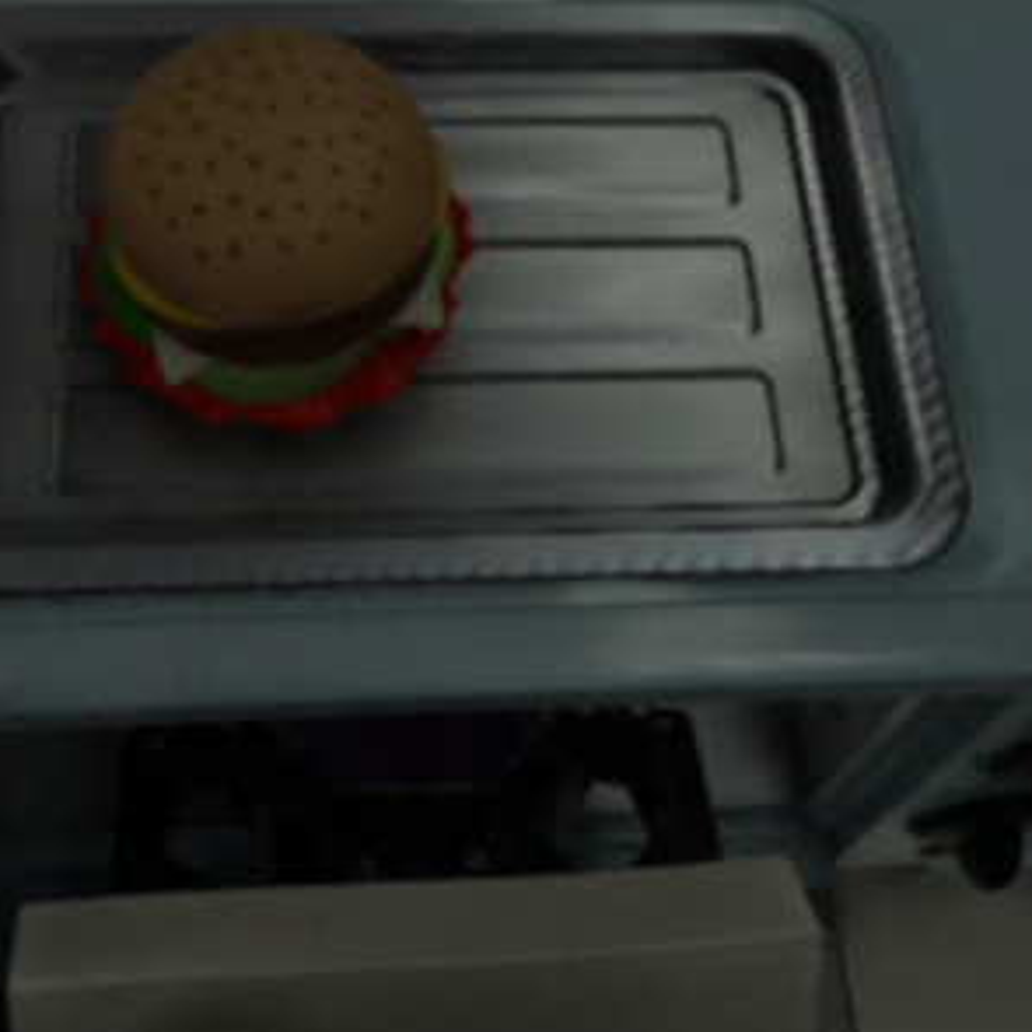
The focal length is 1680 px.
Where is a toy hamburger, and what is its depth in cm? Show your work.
Location: (236, 278)
Edges: (217, 426), (338, 39)
Apparent size = √((338 - 217)² + (426 - 39)²) = 405 px
Real size ≈ 8.1 cm
Depth = focal length · real size / apparent size = 1680 · 8.1 / 405 = 33.6 cm
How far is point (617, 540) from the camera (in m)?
0.34
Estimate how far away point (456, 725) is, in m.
0.43
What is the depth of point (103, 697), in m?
0.33
